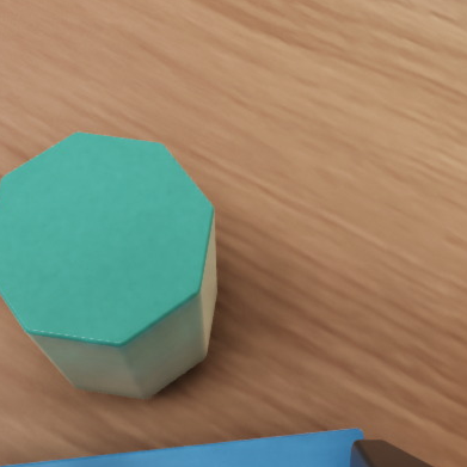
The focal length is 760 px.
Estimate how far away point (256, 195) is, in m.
0.166
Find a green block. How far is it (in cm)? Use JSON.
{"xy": [131, 305], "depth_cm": 11.4}
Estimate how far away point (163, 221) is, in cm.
11.9
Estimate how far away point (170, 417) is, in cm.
15.0
